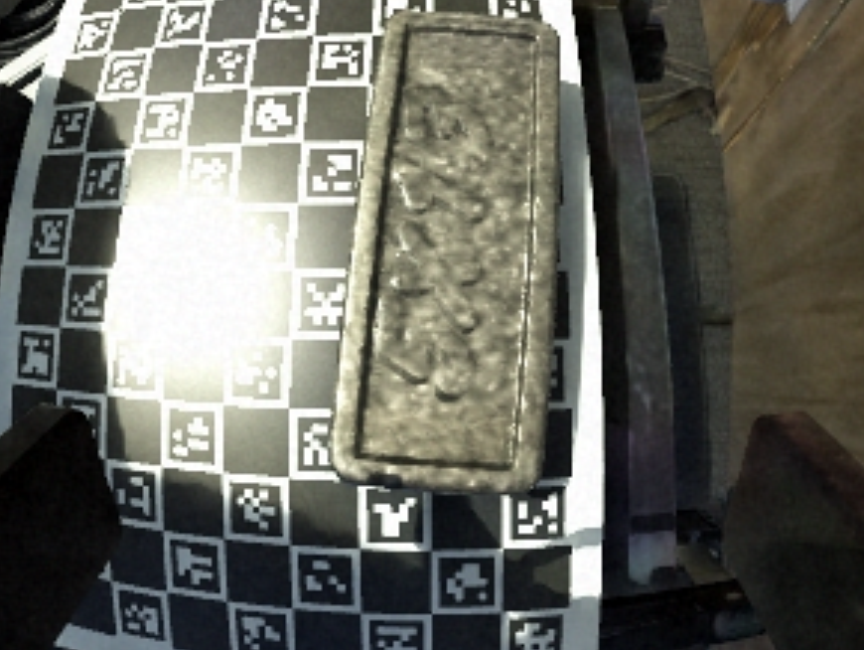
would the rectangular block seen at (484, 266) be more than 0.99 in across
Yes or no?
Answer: yes
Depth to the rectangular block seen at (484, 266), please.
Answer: 139 mm or so.
